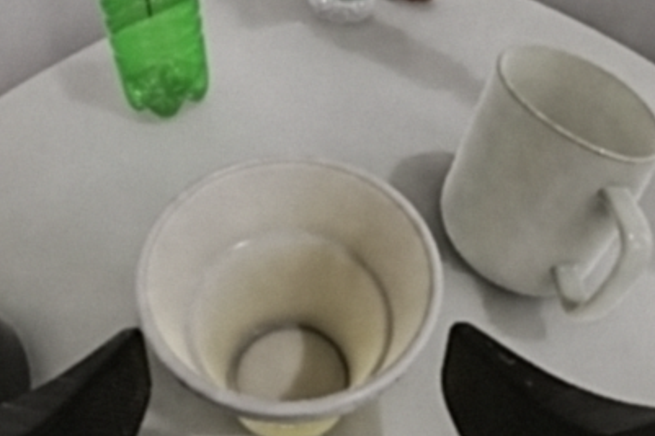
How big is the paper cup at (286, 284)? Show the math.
Real size ≈ 7.1 cm
Opposite edges: (133, 284), (442, 284)
Apparent size = 442 - 133 = 309 px
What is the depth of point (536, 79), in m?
0.189
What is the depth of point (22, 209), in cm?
23.4
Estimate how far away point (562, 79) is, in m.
0.184
